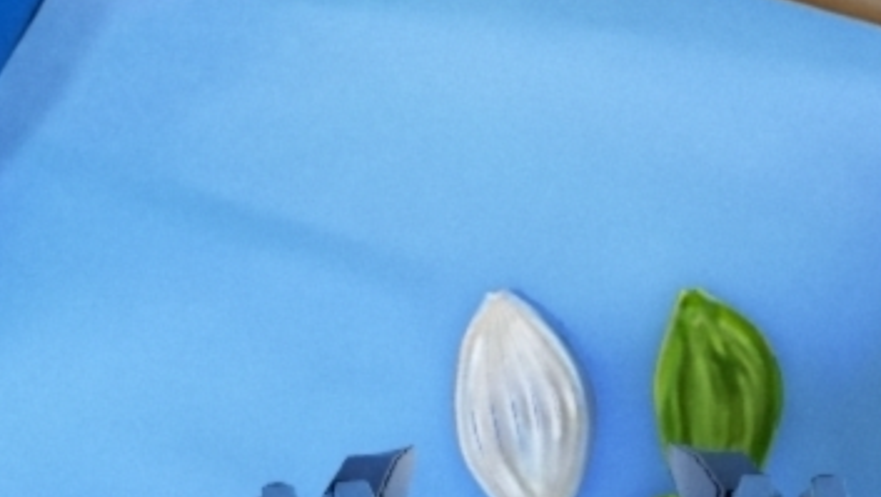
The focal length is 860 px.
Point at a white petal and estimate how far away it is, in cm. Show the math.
Location: (560, 460)
Edges: (454, 411), (595, 424)
Span in the image = √((595 - 454)² + (424 - 411)²) = 142 px
Physical span ≈ 4.4 cm
Depth = focal length × physical span / span in the image = 860 × 4.4 / 142 = 26.6 cm
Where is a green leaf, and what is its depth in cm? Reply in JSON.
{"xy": [695, 368], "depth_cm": 26.3}
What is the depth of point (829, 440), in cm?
25.6
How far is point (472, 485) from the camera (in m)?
0.255
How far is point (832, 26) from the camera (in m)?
0.313
